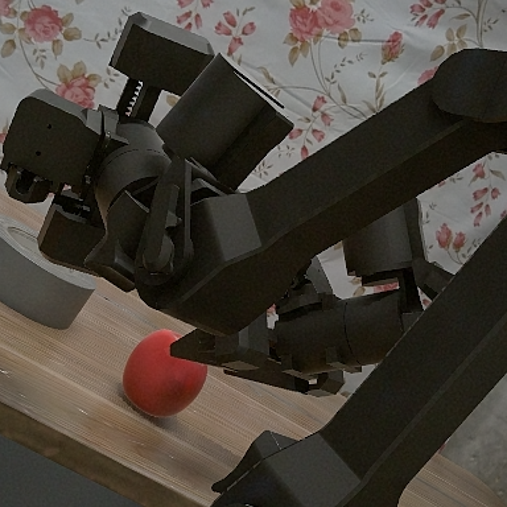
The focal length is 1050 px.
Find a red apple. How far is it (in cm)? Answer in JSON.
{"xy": [161, 396], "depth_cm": 93.7}
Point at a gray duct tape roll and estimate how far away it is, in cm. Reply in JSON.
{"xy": [7, 271], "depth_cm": 97.9}
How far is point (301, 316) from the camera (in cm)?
87.2
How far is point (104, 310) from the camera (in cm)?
121.4
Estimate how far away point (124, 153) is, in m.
0.663
